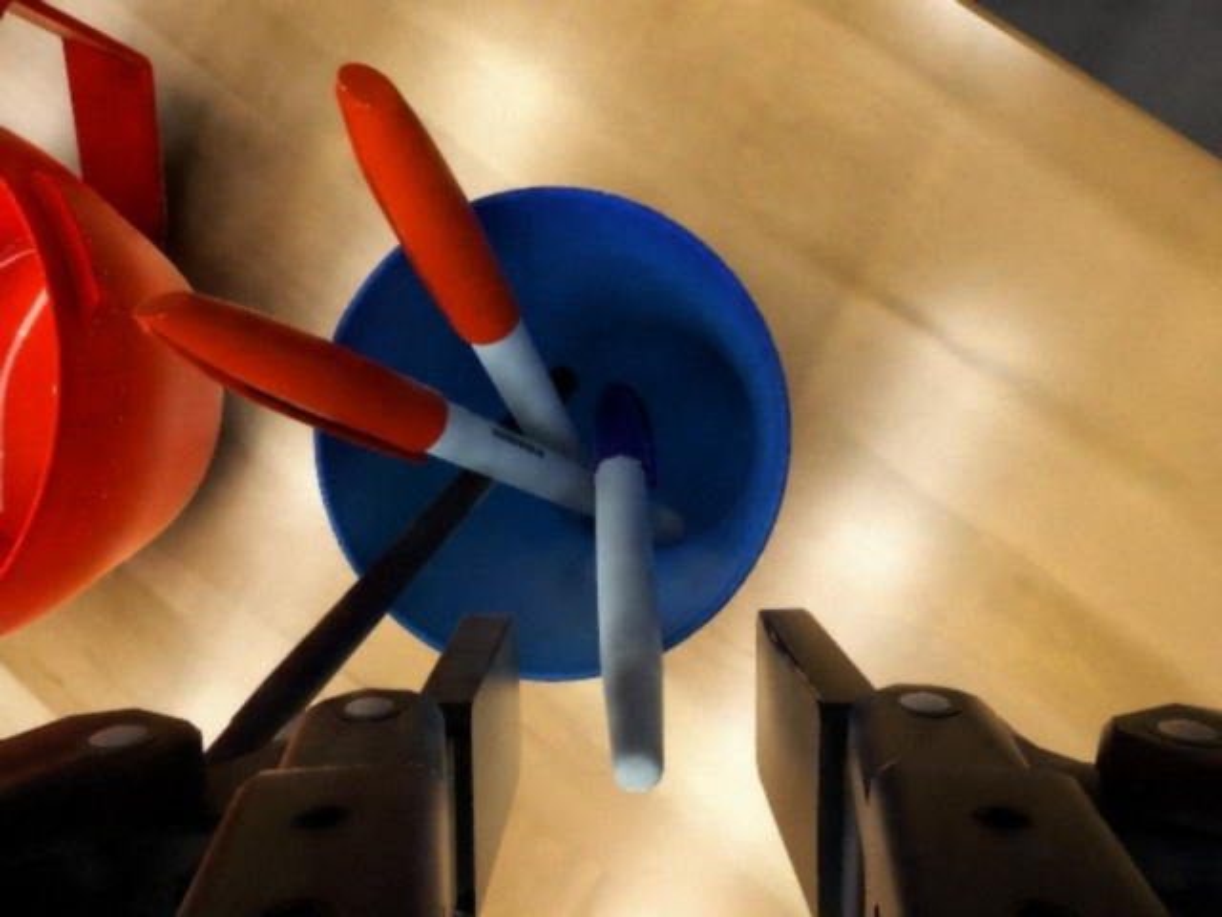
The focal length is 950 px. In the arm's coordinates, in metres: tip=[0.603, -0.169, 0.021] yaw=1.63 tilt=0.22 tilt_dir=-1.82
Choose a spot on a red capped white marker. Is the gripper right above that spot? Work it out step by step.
Red capped white marker: at (506, 365)
Where the gripper would land: (650, 661)
Offset right in the image ~ -0.033 m
Offset up in the image ~ 0.046 m
Image right, in the arm's axes = (cos(yaw), sin(yaw)) = (cos(1.63), sin(1.63)) = (-0.059, 0.998)
Image up, in the arm's axes = (-sin(yaw), cos(yaw)) = (-0.998, -0.059)
Move = offset right * image right + offset up * image up = -0.033 * (-0.059, 0.998) + 0.046 * (-0.998, -0.059) = (-0.044, -0.036) m
Target = tip + move = (0.603, -0.169) + (-0.044, -0.036) = (0.559, -0.205) m
Distance to move = sqrt((-0.044)**2 + (-0.036)**2) = 0.057 m
Lined up (within 0.02 m)? 0.057 >= 0.02, so no
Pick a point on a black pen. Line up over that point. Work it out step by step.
Black pen: at (386, 583)
Where the gripper would land: (650, 661)
Offset right in the image ~ -0.046 m
Offset up in the image ~ 0.009 m
Image right, in the arm's axes = (cos(yaw), sin(yaw)) = (cos(1.63), sin(1.63)) = (-0.059, 0.998)
Image up, in the arm's axes = (-sin(yaw), cos(yaw)) = (-0.998, -0.059)
Move = offset right * image right + offset up * image up = -0.046 * (-0.059, 0.998) + 0.009 * (-0.998, -0.059) = (-0.006, -0.046) m
Target = tip + move = (0.603, -0.169) + (-0.006, -0.046) = (0.597, -0.215) m
Distance to move = sqrt((-0.006)**2 + (-0.046)**2) = 0.046 m
Lined up already (within 0.02 m)? 0.046 >= 0.02, so no
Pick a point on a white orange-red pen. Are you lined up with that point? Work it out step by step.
White orange-red pen: at (468, 440)
Where the gripper would land: (650, 661)
Offset right in the image ~ -0.040 m
Offset up in the image ~ 0.032 m
Image right, in the arm's axes = (cos(yaw), sin(yaw)) = (cos(1.63), sin(1.63)) = (-0.059, 0.998)
Image up, in the arm's axes = (-sin(yaw), cos(yaw)) = (-0.998, -0.059)
Move = offset right * image right + offset up * image up = -0.040 * (-0.059, 0.998) + 0.032 * (-0.998, -0.059) = (-0.030, -0.042) m
Target = tip + move = (0.603, -0.169) + (-0.030, -0.042) = (0.573, -0.211) m
Distance to move = sqrt((-0.030)**2 + (-0.042)**2) = 0.052 m
Lined up (within 0.02 m)? 0.052 >= 0.02, so no
